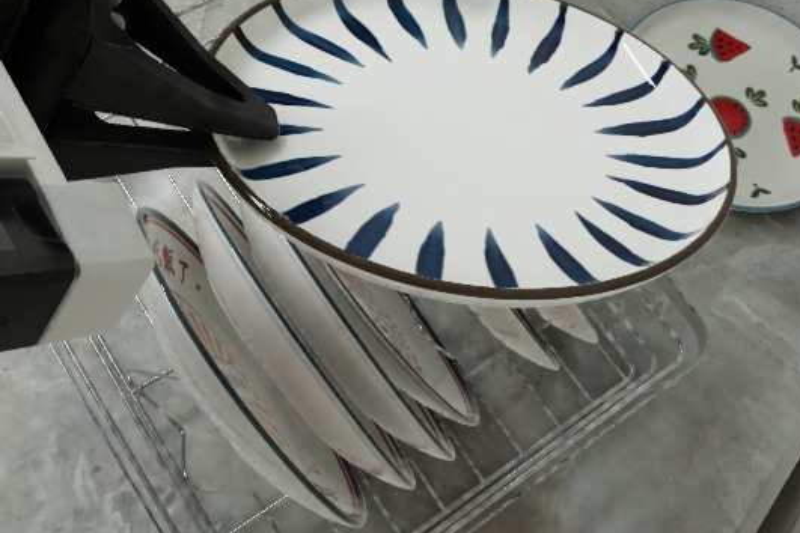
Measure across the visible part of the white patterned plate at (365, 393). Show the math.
Real span ≈ 14.6 cm
Edge pixels: (244, 228), (432, 455)
Apparent span = √((432 - 244)² + (455 - 228)²) = 295 px
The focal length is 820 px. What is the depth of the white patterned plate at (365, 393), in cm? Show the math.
Distance = focal length · real span / apparent span = 820 · 14.6 / 295 = 40.6 cm
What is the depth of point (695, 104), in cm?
34.5
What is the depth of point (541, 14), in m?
0.386
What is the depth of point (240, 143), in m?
0.288
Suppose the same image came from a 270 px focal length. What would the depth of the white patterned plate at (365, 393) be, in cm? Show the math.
Distance = focal length · real span / apparent span = 270 · 14.6 / 295 = 13.4 cm
